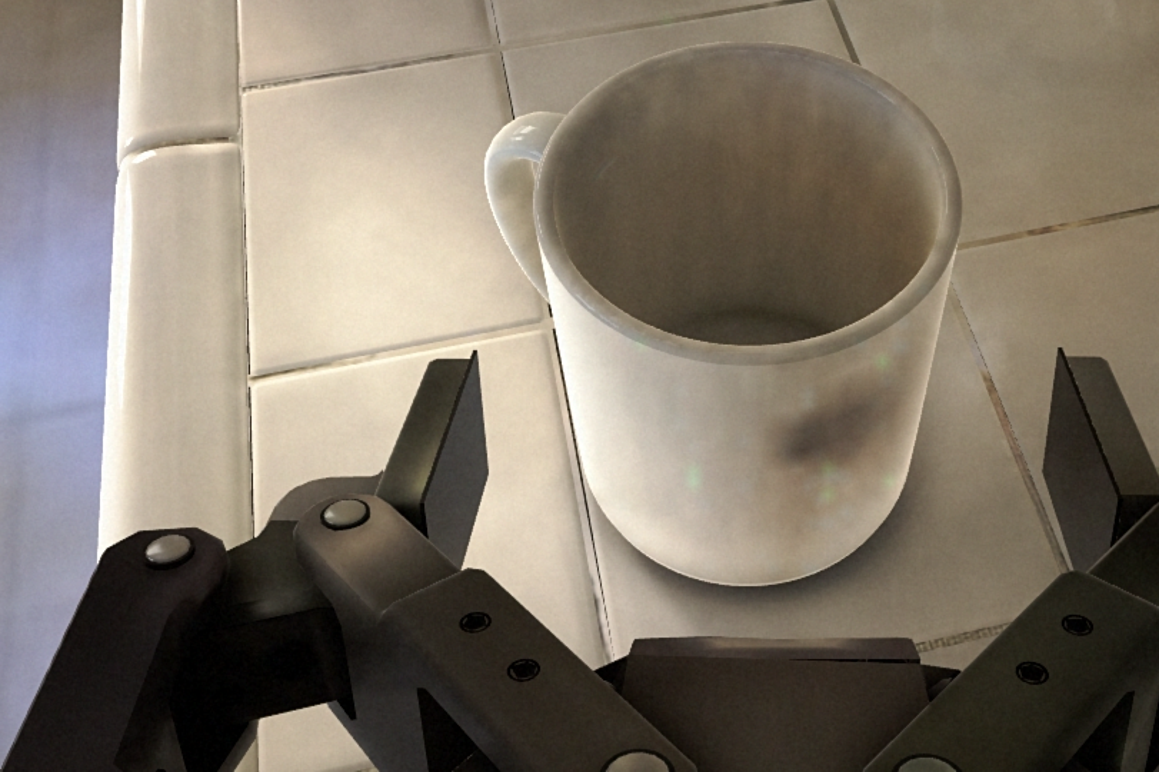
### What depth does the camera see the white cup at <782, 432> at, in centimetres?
About 26.7 centimetres.

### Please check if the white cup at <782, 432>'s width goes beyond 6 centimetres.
Yes.

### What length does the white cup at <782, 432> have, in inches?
About 4.7 inches.

